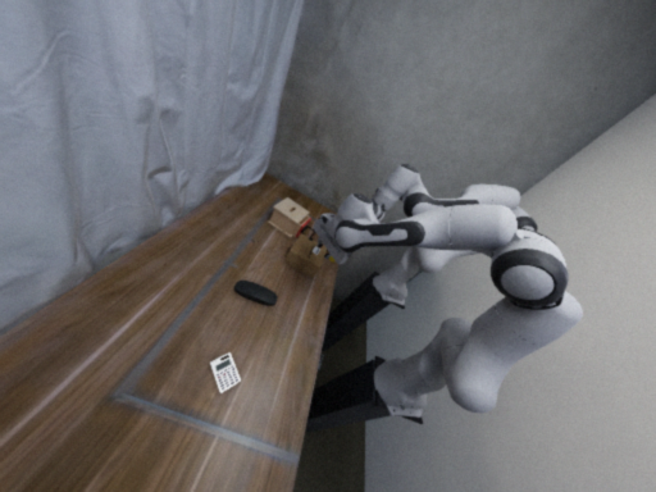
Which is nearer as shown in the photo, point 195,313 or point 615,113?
point 195,313

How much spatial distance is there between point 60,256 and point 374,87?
1.33 metres

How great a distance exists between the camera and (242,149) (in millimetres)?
1043

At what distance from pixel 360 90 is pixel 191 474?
1.52 metres

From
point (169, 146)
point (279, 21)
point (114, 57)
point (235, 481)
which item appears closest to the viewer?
point (114, 57)

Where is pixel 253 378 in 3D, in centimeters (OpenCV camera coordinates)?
(-22.1, 39.1, 58.6)

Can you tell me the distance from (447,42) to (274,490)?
167.6cm

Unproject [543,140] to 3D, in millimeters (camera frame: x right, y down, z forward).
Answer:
(1115, -546, 1027)

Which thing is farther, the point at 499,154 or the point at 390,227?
the point at 499,154

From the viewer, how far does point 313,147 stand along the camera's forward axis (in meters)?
1.25

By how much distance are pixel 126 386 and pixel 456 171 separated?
1.63 metres

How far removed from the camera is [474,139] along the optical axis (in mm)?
1078

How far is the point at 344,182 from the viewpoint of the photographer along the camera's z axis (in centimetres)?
134.9

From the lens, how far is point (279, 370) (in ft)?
2.08

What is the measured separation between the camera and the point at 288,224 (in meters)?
1.03

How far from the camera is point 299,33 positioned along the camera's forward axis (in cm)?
96.2

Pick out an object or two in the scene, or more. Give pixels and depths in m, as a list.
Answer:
- calculator (223,381): 0.545 m
- dark grey glasses case (250,292): 0.718 m
- cardboard box (300,256): 0.892 m
- wooden drawer box (292,217): 1.013 m

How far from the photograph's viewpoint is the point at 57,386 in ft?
1.37
